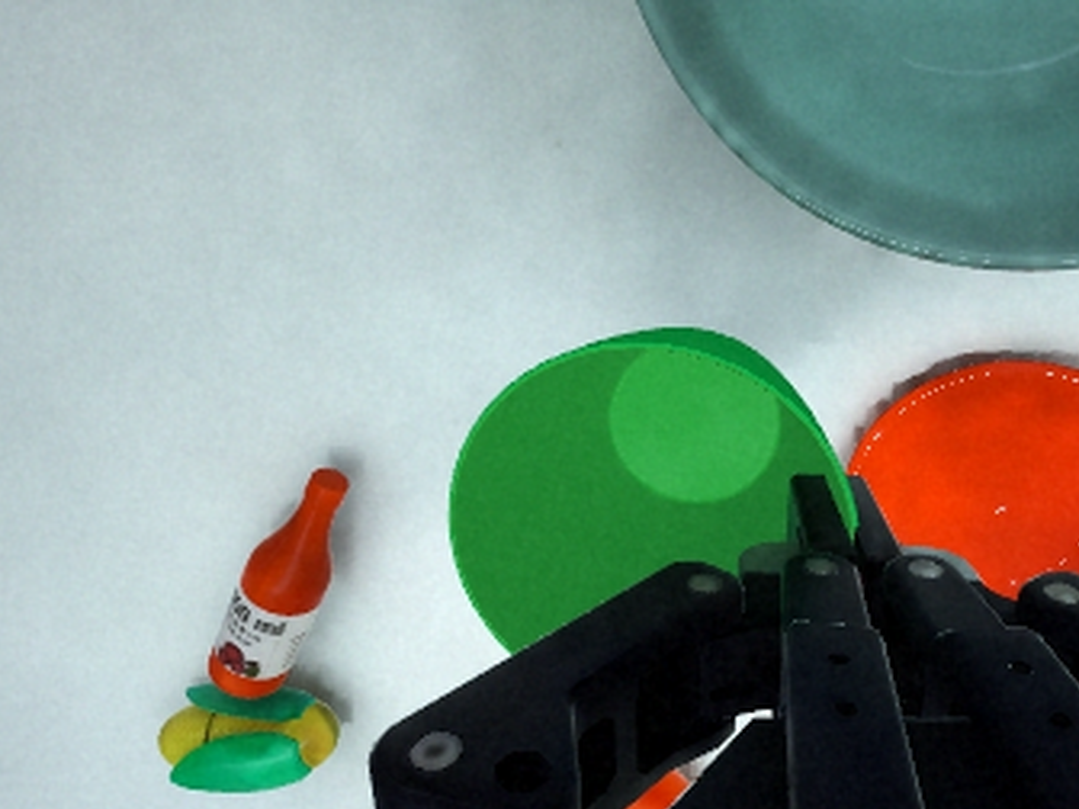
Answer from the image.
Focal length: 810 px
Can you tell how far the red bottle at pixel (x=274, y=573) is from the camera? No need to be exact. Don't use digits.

thirty-one centimetres

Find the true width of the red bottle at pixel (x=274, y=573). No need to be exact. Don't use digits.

three centimetres

